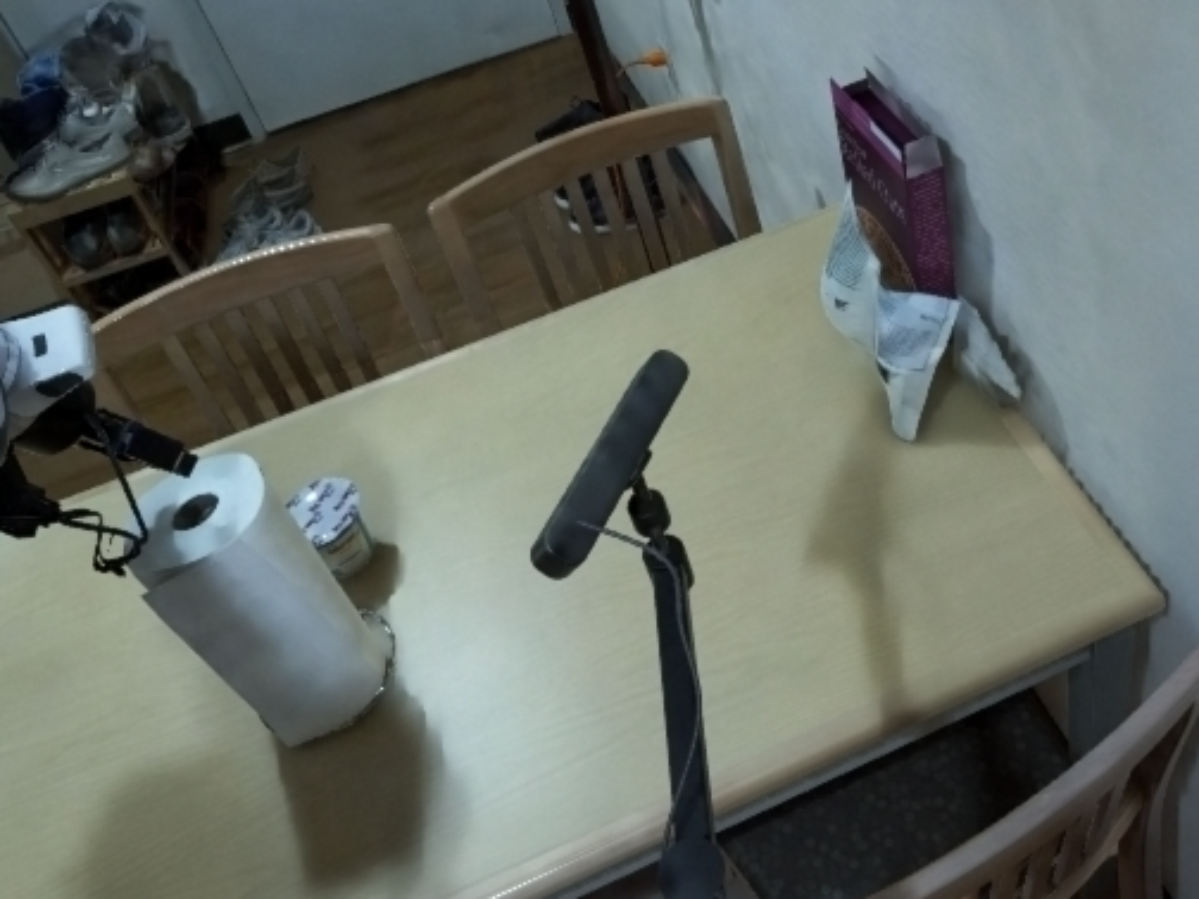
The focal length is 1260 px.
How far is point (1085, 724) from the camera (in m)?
1.462
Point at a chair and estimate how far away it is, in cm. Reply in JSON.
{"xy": [986, 800], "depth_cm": 145.9}
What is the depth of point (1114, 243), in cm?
113.4
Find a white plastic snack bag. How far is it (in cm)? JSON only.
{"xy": [900, 353], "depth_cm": 142.6}
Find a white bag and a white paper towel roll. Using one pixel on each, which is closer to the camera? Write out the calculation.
White bag: pixel (857, 262), depth ≈ 147.9 cm
White paper towel roll: pixel (319, 674), depth ≈ 126.5 cm
Comparison: 126.5 < 147.9
Closer to the camera: white paper towel roll
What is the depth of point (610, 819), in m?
1.197
